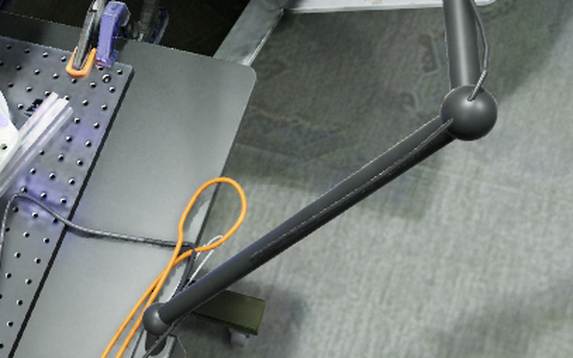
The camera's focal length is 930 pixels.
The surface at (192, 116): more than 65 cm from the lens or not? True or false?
True

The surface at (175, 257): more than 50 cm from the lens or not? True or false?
True

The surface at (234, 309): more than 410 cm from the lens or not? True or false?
False

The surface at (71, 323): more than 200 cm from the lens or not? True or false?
False

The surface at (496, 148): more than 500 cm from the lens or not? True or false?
False

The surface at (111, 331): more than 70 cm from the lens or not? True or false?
True

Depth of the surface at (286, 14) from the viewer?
211.5 cm

